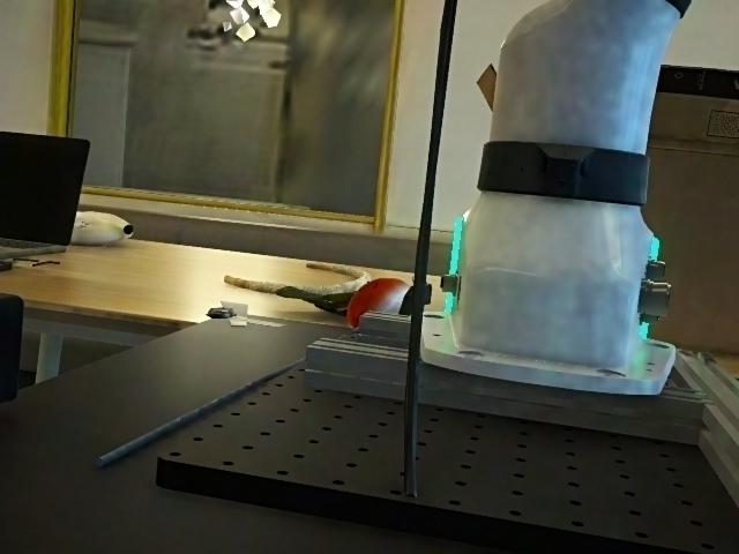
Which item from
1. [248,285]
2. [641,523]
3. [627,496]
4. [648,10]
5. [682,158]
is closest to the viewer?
[641,523]

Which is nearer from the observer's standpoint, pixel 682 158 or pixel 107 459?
pixel 107 459

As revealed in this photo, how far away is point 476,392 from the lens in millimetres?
521

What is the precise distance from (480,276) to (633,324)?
10.0cm

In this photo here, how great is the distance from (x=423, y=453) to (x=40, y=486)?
6.99 inches

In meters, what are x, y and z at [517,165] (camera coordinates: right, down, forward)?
(0.098, -0.074, 0.560)

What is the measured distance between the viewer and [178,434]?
1.485ft

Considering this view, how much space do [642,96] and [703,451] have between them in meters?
0.24

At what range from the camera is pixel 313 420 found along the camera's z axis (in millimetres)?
459

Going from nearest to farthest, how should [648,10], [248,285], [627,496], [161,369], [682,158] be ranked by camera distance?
[627,496] < [648,10] < [161,369] < [682,158] < [248,285]

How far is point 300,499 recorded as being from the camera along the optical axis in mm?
361

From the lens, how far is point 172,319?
0.96 meters

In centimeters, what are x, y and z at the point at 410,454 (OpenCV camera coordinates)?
(1.8, 7.7, 36.9)

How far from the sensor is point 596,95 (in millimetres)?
550

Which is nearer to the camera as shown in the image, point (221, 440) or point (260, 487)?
point (260, 487)

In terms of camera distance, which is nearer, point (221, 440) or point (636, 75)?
point (221, 440)

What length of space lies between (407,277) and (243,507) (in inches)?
53.28

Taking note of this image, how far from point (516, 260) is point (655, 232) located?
0.65m

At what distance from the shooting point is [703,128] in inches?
41.91

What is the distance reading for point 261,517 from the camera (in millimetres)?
353

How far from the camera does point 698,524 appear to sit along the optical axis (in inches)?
14.35

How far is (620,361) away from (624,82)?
0.19 metres

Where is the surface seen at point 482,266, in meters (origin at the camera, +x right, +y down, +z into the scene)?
(0.068, -0.007, 0.512)
